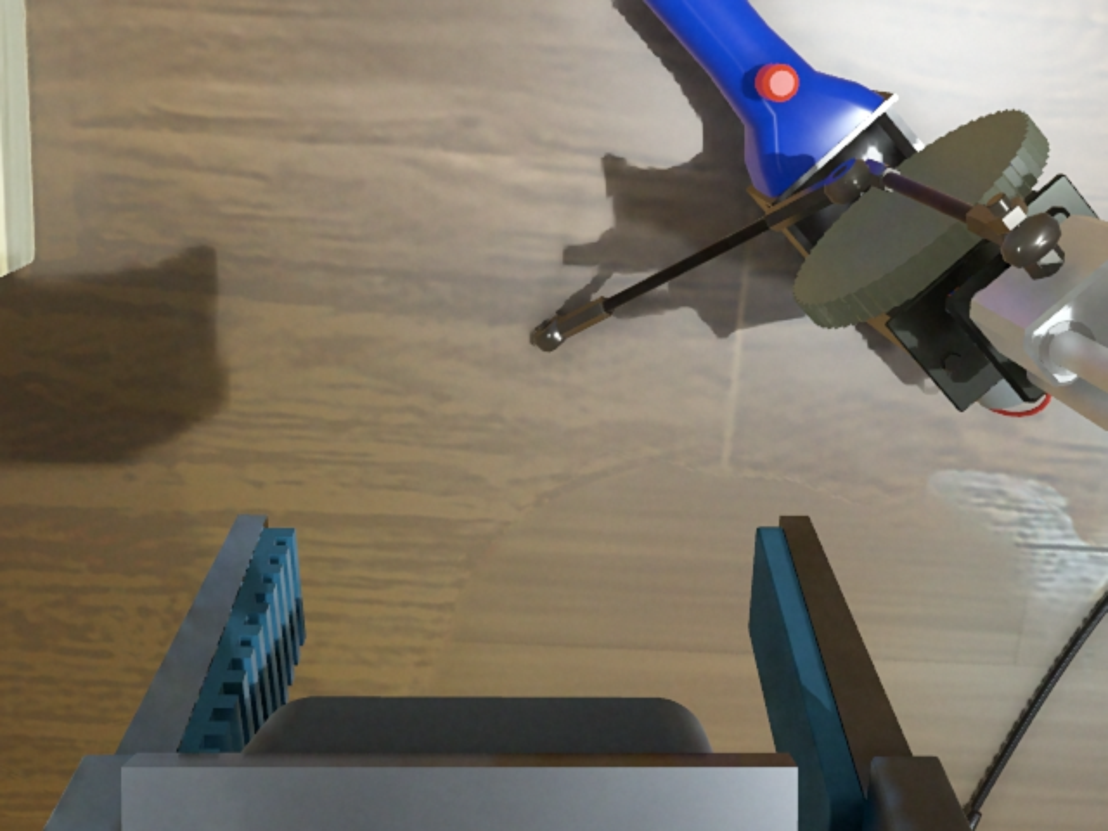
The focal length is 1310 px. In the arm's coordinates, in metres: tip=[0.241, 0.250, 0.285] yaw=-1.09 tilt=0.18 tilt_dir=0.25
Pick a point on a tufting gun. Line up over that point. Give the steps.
Tufting gun: pixel (873, 231)
Going straight down, the gripper lands at: (505, 218)
Error right in the image ≈ 0.113 m
Error up in the image ≈ 0.007 m
Image right, in the arm's axes = (cos(yaw), sin(yaw)) = (cos(-1.09), sin(-1.09)) = (0.462, -0.887)
Image up, in the arm's axes = (-sin(yaw), cos(yaw)) = (0.887, 0.462)
Move = error right · image right + error up · image up = 0.113 · (0.462, -0.887) + 0.007 · (0.887, 0.462) = (0.058, -0.097) m
New position = tip + move = (0.241, 0.250) + (0.058, -0.097) = (0.299, 0.153) m
Length of the move = √(0.058² + (-0.097)²) = 0.113 m
Already lined up (within 0.02 m)? 0.113 ≥ 0.02, so no
